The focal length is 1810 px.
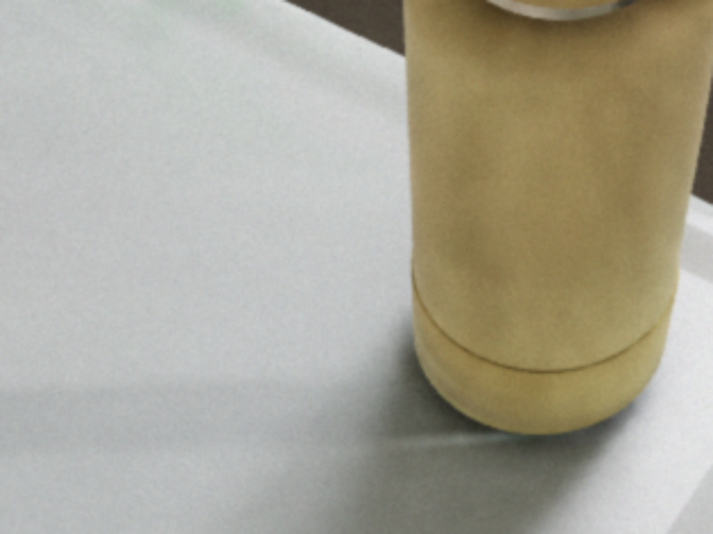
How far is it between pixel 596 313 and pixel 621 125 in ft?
0.318

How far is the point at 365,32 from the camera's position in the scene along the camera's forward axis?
2.268 meters

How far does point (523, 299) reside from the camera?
586 mm

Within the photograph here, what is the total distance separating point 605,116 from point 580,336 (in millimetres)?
115

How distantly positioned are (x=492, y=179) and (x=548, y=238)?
3.0 centimetres

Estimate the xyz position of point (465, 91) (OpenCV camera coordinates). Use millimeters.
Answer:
(30, -49, 513)

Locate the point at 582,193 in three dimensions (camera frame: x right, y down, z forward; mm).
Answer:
(66, -21, 538)

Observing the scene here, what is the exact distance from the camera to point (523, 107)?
50.7 cm

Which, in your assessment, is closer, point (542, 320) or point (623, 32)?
point (623, 32)

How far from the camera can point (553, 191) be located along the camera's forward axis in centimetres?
53.6

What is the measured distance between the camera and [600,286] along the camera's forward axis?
22.92 inches

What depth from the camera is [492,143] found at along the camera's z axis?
1.722 feet

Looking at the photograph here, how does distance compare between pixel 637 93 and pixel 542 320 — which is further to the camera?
pixel 542 320

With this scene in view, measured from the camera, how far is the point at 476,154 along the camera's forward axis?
1.750 feet

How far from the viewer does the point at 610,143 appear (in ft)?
1.708

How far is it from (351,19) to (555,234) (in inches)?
69.09

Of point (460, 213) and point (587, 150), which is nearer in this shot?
point (587, 150)

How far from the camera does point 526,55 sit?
0.496 metres

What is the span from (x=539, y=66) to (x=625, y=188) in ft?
0.207

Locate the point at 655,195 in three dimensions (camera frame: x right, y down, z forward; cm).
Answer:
(9.0, -2.1, 55.5)

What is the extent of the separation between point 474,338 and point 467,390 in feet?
0.115
